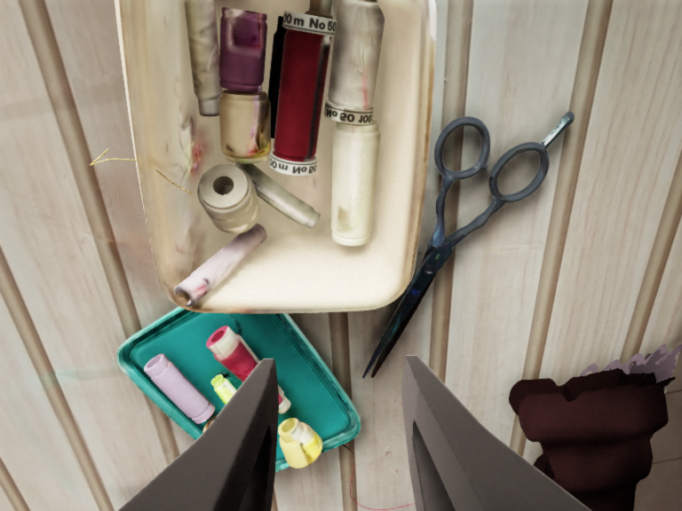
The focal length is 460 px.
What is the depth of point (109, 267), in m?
0.236
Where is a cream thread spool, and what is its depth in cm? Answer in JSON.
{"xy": [359, 187], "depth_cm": 19.8}
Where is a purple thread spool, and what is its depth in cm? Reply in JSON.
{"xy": [235, 55], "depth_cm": 17.5}
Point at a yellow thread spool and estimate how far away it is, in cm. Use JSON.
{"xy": [292, 432], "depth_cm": 25.6}
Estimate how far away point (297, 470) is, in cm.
31.0
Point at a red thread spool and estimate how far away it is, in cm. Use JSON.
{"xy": [299, 98], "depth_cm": 17.2}
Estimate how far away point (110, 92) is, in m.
0.198
